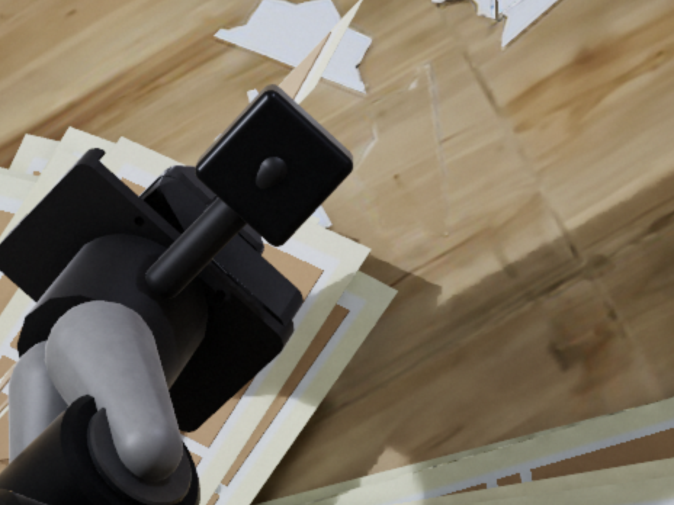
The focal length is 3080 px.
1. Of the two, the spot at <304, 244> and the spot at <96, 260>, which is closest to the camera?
The spot at <96, 260>.
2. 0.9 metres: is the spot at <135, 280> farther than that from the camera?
Yes.
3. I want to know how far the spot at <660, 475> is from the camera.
1.38 metres.
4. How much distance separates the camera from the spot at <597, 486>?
1.39 metres.
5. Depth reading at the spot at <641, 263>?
1.45 metres.
